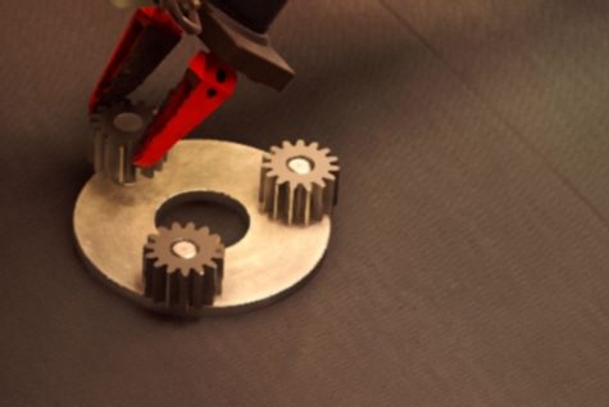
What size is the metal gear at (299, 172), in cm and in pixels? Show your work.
Physical size ≈ 4.4 cm
Opposite edges: (299, 140), (299, 219)
Apparent size = 219 − 140 = 79 px
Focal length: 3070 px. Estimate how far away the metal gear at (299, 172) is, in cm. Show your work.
Distance = focal length × physical size / apparent size = 3070 × 4.4 / 79 = 171.0 cm
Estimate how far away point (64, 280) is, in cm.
161.2
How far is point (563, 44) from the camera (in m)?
1.801
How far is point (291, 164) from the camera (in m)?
1.644
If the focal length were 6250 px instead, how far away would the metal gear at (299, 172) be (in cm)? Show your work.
Distance = focal length × physical size / apparent size = 6250 × 4.4 / 79 = 348.1 cm
